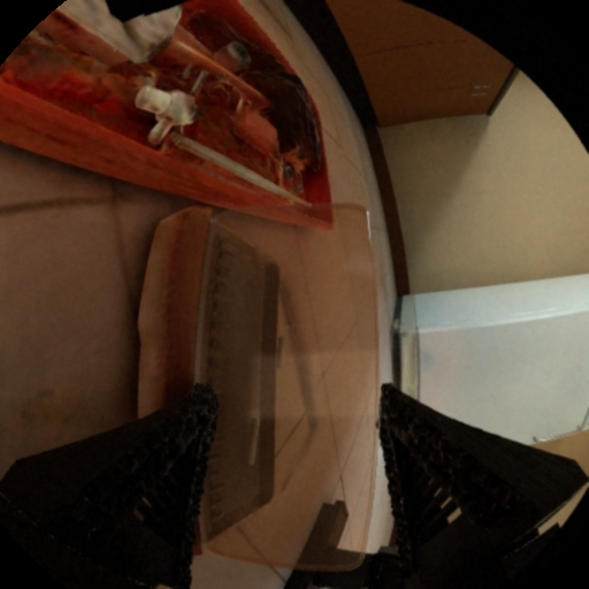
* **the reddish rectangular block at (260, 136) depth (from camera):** 15.2 cm.
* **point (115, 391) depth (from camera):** 8.9 cm.
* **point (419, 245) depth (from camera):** 148.5 cm.
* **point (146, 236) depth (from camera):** 11.4 cm.
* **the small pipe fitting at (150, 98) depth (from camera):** 7.7 cm.
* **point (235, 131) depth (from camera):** 14.3 cm.
